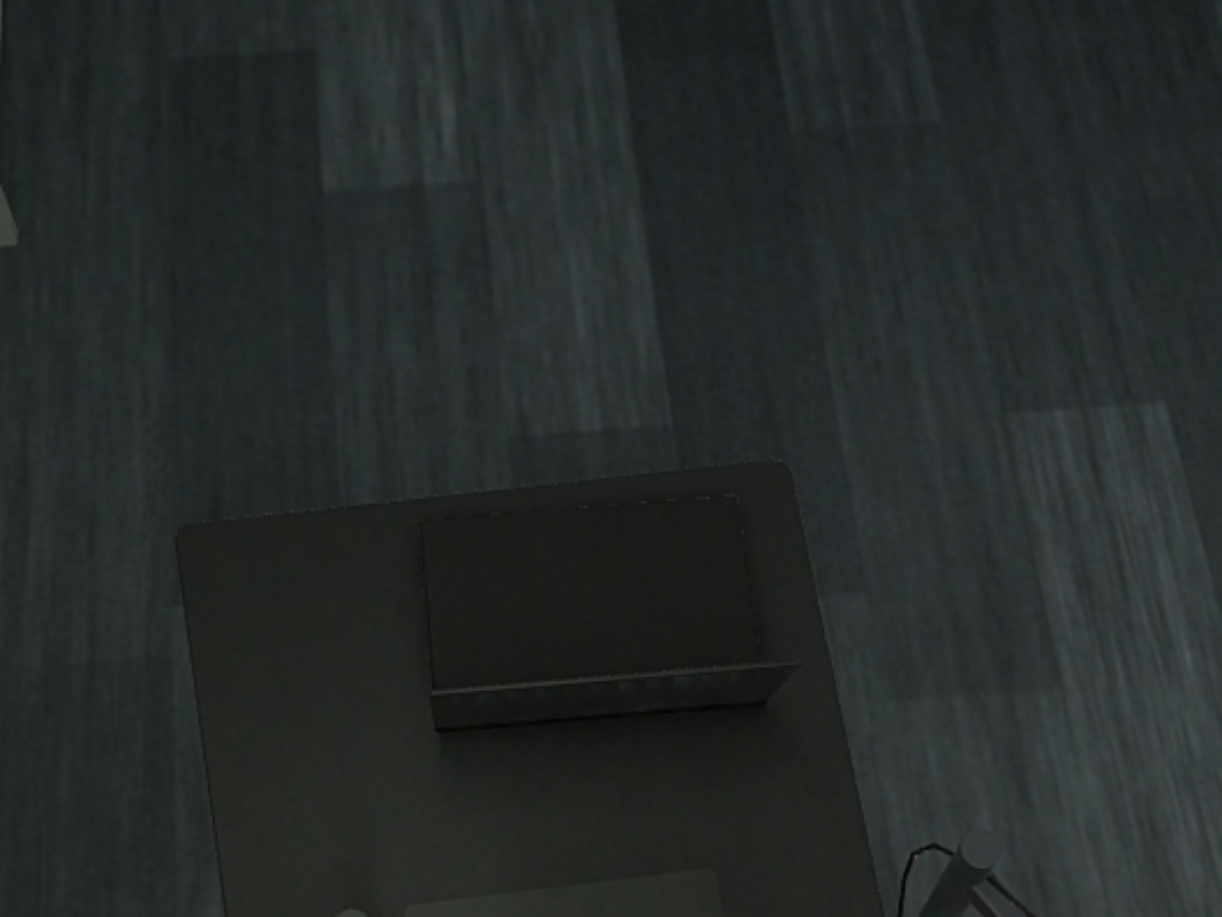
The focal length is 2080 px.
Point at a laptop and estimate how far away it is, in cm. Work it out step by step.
Location: (548, 585)
Edges: (427, 626), (752, 599)
Apparent size = √((752 − 427)² + (626 − 599)²) = 326 px
Physical size ≈ 33.8 cm
Distance from the camera = focal length × physical size / apparent size = 2080 × 33.8 / 326 = 215.7 cm
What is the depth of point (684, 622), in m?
2.149
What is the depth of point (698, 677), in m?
1.905
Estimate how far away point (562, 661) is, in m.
2.127
